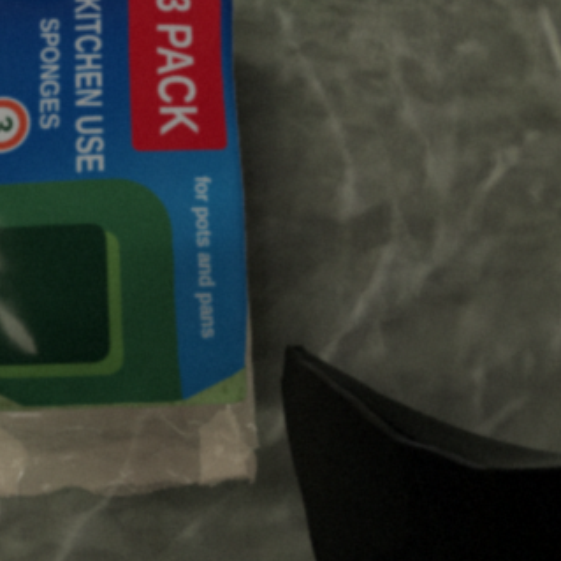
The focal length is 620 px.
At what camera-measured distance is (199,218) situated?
0.152 metres

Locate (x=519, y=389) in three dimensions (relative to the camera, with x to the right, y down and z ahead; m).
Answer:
(0.097, 0.041, 0.236)

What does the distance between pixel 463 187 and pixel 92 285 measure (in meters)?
0.154

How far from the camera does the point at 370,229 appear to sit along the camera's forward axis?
0.225 meters

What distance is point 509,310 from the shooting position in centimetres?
23.8

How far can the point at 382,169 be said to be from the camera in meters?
0.229

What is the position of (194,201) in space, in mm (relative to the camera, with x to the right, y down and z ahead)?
(-21, -20, 152)

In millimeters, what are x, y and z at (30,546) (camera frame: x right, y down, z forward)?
(-82, 91, 186)

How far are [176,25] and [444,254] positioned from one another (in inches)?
5.12

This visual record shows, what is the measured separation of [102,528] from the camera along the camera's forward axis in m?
0.193

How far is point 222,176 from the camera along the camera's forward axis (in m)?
0.155

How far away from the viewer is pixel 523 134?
24.7 cm

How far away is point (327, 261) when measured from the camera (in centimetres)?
22.0

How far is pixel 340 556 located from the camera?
0.114 metres
